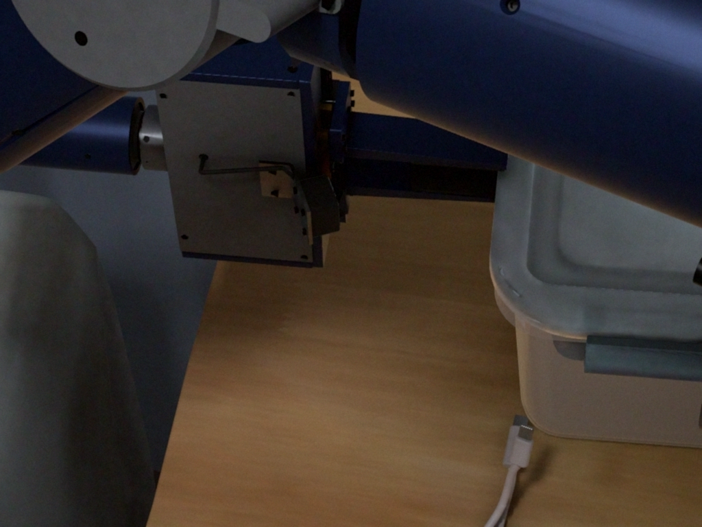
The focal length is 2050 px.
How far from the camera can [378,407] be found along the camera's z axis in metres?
1.213

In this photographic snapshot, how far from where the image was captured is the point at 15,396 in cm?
142.6

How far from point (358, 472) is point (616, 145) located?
2.188ft

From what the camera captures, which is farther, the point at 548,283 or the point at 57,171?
the point at 57,171

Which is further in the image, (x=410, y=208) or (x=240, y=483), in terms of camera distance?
(x=410, y=208)

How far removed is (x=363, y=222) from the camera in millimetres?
1302

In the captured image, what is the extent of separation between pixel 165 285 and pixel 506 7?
1.252m

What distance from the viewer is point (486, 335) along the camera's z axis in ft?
4.081

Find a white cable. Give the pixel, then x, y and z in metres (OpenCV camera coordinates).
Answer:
[520, 448], at (0.092, 0.100, 1.115)

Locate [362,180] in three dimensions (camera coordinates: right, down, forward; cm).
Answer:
(0.6, -4.5, 112.3)

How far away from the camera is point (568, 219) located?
1084mm

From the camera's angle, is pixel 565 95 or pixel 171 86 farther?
pixel 171 86

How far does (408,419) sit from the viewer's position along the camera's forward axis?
3.960 feet

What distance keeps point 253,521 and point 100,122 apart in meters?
0.243

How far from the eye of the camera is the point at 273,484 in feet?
3.878

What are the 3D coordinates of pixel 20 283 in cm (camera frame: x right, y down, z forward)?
(-22.9, 1.4, 142.2)

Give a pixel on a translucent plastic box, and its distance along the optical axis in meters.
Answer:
(651, 403), 1.135 meters

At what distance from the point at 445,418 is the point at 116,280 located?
652mm

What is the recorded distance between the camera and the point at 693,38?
0.522 metres
